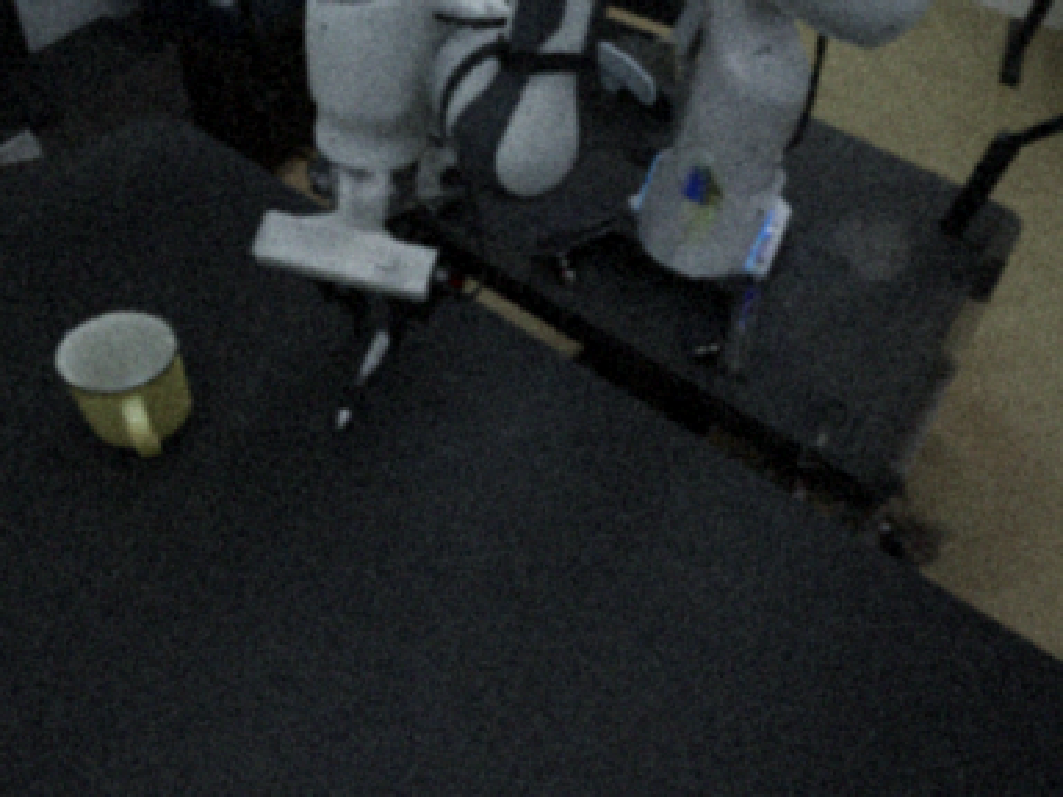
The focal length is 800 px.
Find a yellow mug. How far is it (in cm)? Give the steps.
Location: (128, 391)
Endpoints: (91, 315), (170, 434)
Size in pixels = √((170 - 91)² + (434 - 315)²) = 143 px
Physical size ≈ 12.1 cm
Distance from the camera = focal length × physical size / size in pixels = 800 × 12.1 / 143 = 67.7 cm
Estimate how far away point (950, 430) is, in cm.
190.0
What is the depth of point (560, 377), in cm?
83.7
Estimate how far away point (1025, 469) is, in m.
1.85
